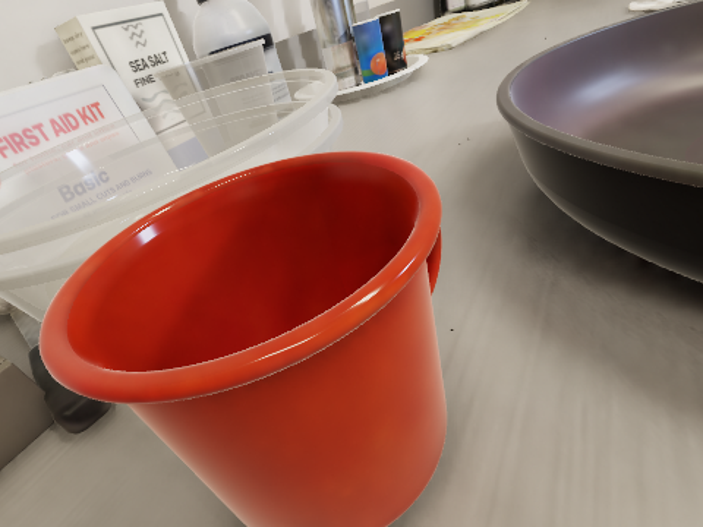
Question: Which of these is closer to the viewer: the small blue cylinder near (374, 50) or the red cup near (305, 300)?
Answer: The red cup.

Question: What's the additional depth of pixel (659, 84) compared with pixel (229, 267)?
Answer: 5.8 in.

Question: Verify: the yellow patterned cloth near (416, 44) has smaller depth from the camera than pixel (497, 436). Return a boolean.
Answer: False

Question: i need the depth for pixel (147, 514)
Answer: 4.7 in.

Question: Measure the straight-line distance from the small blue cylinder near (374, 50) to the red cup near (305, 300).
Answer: 20.5 in.

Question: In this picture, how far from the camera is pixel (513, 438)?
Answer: 4.5 in.

